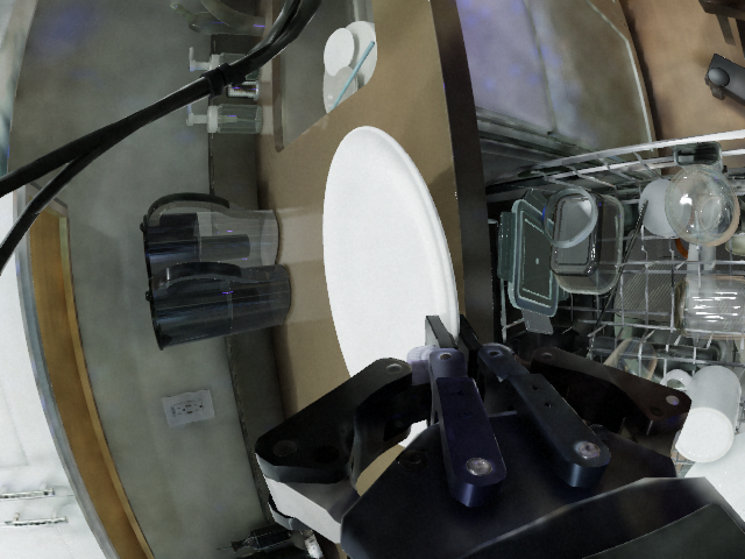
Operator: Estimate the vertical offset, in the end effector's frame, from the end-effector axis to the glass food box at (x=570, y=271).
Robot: 0.047 m down.
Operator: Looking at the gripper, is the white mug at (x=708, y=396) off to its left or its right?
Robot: Right.
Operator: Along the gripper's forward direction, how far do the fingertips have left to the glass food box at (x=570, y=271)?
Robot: 0.267 m.
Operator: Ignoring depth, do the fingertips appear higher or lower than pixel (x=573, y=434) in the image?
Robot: Higher.
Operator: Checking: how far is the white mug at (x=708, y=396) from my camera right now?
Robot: 0.290 m.
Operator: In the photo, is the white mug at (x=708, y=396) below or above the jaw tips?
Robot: Below.
